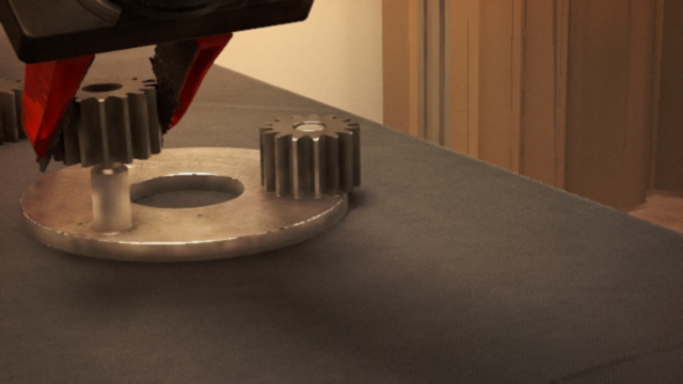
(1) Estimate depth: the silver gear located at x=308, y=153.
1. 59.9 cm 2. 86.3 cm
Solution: 1. 59.9 cm
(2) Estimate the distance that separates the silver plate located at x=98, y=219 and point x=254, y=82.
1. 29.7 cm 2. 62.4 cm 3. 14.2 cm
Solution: 1. 29.7 cm
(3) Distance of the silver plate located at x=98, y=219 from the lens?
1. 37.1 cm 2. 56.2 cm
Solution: 2. 56.2 cm
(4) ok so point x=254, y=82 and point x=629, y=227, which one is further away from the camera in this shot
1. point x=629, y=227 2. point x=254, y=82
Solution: 2. point x=254, y=82
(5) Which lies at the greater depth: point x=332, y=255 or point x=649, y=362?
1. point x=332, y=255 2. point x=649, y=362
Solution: 1. point x=332, y=255
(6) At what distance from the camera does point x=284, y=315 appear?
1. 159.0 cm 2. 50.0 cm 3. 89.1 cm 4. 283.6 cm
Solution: 2. 50.0 cm
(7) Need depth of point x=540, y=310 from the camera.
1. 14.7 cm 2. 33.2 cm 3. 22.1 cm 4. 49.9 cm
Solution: 4. 49.9 cm
